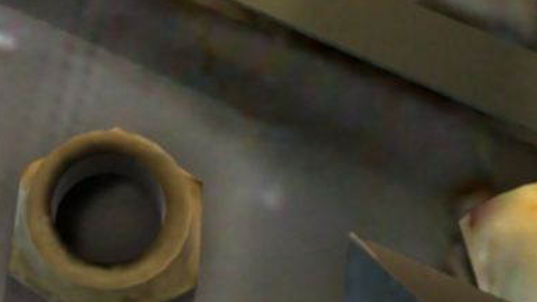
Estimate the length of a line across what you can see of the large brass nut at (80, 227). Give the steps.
Physical size ≈ 2.4 cm
Edges: (15, 219), (200, 243)
Size in the image = √((200 − 15)² + (243 − 219)²) = 187 px
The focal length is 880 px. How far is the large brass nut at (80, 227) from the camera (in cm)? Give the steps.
Distance from the camera = focal length × physical size / size in the image = 880 × 2.4 / 187 = 11.3 cm
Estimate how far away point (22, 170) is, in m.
0.121
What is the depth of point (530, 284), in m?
0.110
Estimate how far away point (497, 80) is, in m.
0.122
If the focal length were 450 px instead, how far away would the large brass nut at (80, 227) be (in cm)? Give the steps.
Distance from the camera = focal length × physical size / size in the image = 450 × 2.4 / 187 = 5.8 cm
